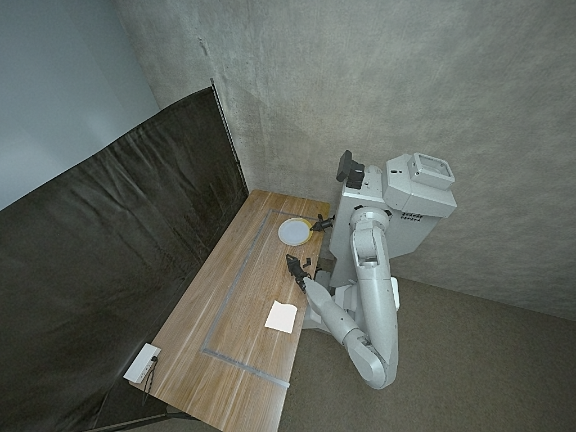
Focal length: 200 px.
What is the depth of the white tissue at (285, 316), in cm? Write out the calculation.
True size ≈ 14.2 cm
Edges: (269, 313), (294, 319)
Size in the image = √((294 - 269)² + (319 - 313)²) = 26 px
Depth = focal length · true size / size in the image = 200 · 14.2 / 26 = 109.2 cm
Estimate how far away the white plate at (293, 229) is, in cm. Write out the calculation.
True size ≈ 25.9 cm
Edges: (278, 231), (312, 231)
Size in the image = 312 - 278 = 34 px
Depth = focal length · true size / size in the image = 200 · 25.9 / 34 = 152.4 cm
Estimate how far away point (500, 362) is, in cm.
163.8
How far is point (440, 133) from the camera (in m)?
1.120
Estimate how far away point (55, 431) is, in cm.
65.6
